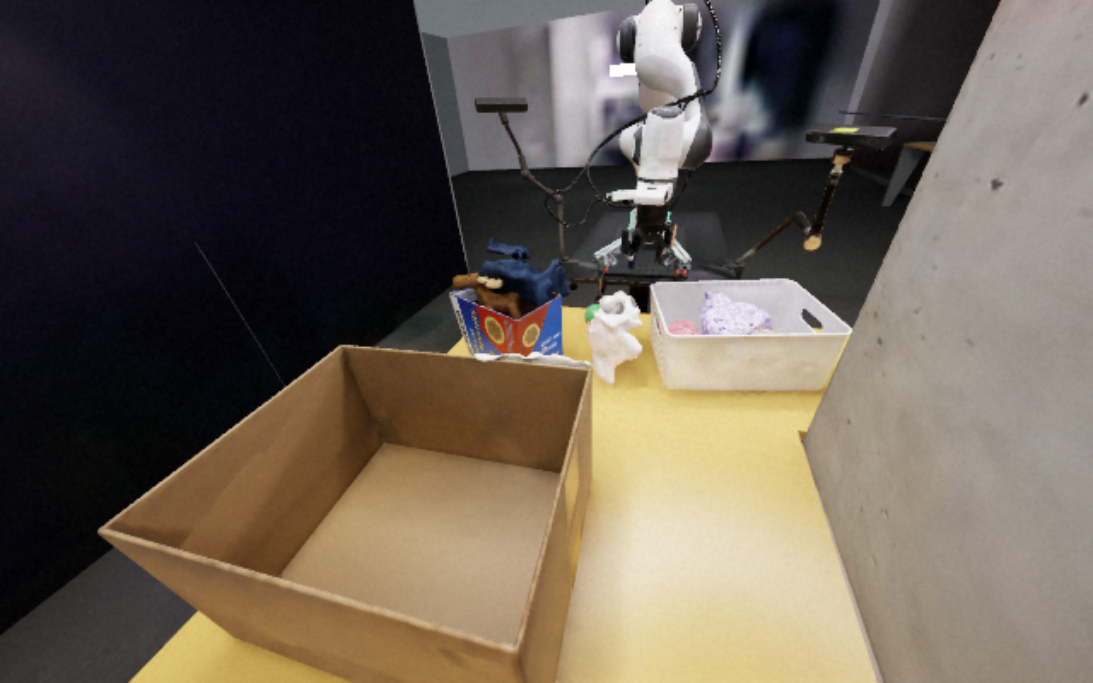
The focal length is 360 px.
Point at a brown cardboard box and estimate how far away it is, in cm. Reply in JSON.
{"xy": [379, 572], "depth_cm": 56.8}
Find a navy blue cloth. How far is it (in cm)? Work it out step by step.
Pixel: (535, 280)
Opposite edges: (485, 262), (568, 288)
Size in the image = sqrt((568 - 485)**2 + (288 - 262)**2) = 87 px
Real size ~ 21.1 cm
Depth = focal length * real size / size in the image = 360 * 21.1 / 87 = 87.3 cm
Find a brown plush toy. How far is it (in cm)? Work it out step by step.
Pixel: (473, 279)
Opposite edges: (454, 278), (518, 303)
Size in the image = sqrt((518 - 454)**2 + (303 - 278)**2) = 69 px
Real size ~ 16.9 cm
Depth = focal length * real size / size in the image = 360 * 16.9 / 69 = 88.2 cm
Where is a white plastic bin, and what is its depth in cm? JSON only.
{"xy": [721, 357], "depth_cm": 81.3}
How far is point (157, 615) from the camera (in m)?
1.230
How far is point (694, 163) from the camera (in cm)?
84.9
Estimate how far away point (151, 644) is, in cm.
116.0
